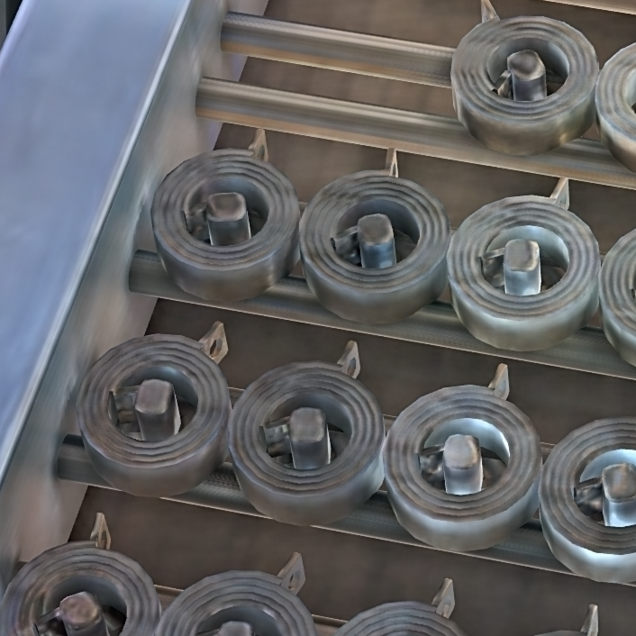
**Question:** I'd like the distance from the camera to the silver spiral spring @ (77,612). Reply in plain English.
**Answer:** About 41.7cm.

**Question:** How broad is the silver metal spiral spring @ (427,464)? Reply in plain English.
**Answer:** About 2.2cm across.

